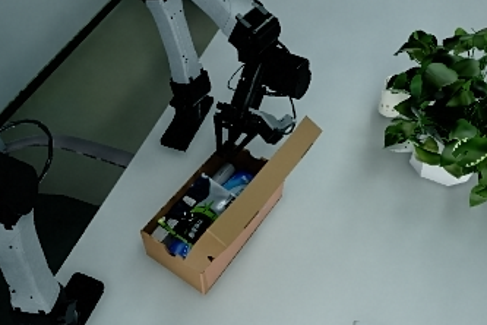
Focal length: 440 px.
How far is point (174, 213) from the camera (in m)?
0.895
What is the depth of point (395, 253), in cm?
88.5
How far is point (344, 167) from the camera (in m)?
1.030
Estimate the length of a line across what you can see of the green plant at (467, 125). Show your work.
True size ≈ 30.5 cm
Edges: (467, 32), (467, 180)
Size in the image = 180 - 32 = 148 px
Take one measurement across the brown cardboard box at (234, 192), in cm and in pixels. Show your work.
True size ≈ 17.4 cm
Edges: (200, 165), (265, 216)
Size in the image = sqrt((265 - 200)^2 + (216 - 165)^2) = 83 px
